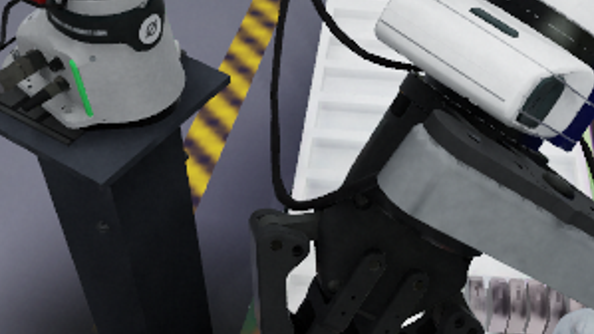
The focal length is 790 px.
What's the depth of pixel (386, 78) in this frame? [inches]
41

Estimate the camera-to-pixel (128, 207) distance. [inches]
42

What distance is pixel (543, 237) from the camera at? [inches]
11

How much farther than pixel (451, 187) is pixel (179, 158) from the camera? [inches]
34

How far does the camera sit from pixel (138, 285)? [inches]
46

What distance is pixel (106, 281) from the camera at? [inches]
48

